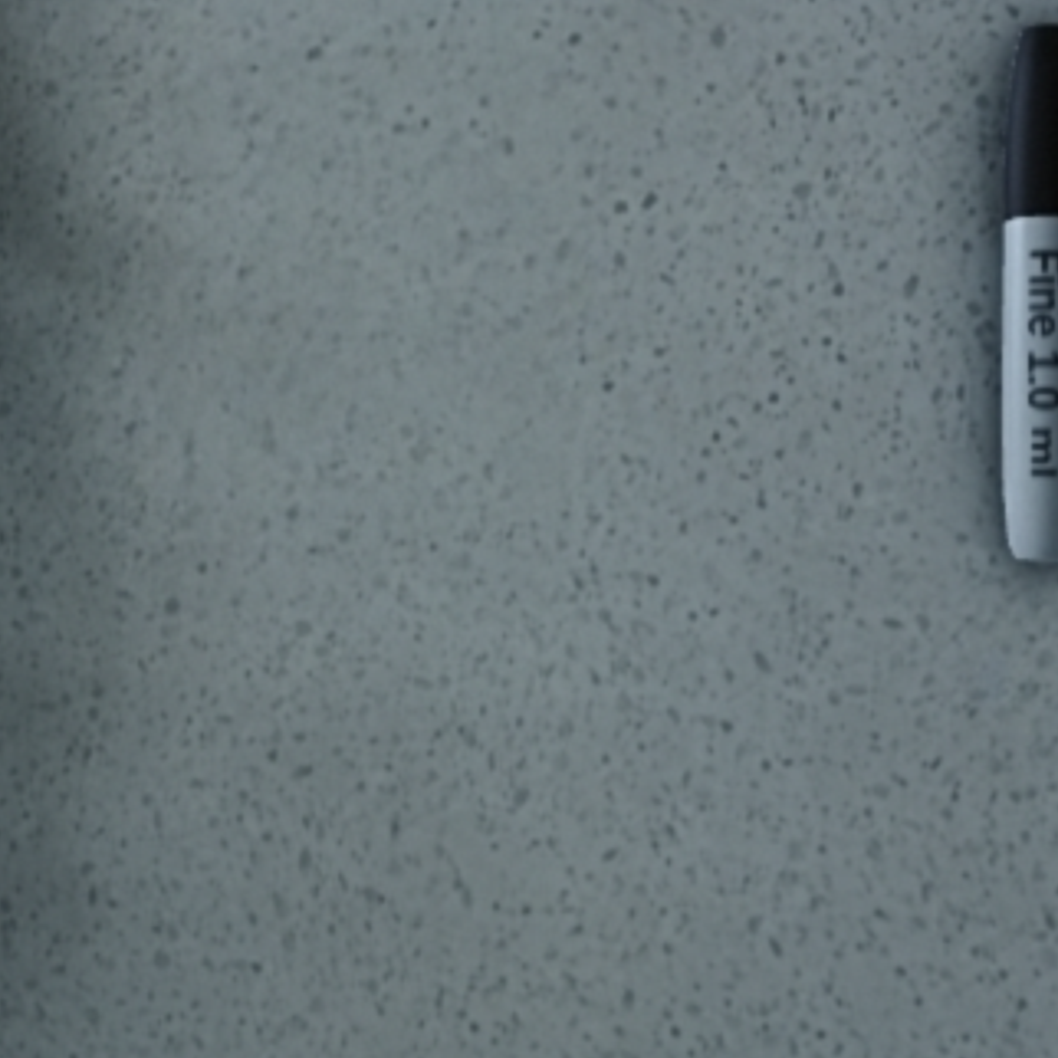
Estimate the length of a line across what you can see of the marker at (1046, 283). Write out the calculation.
Real size ≈ 13.8 cm
Endpoints: (1046, 23), (1046, 561)
Apparent size = 561 - 23 = 538 px
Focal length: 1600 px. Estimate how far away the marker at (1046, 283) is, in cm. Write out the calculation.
Depth = focal length · real size / apparent size = 1600 · 13.8 / 538 = 41.0 cm
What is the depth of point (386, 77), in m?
0.469
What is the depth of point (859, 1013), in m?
0.417
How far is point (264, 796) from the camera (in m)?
0.456
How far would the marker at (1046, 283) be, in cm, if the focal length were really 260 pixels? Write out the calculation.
Depth = focal length · real size / apparent size = 260 · 13.8 / 538 = 6.7 cm
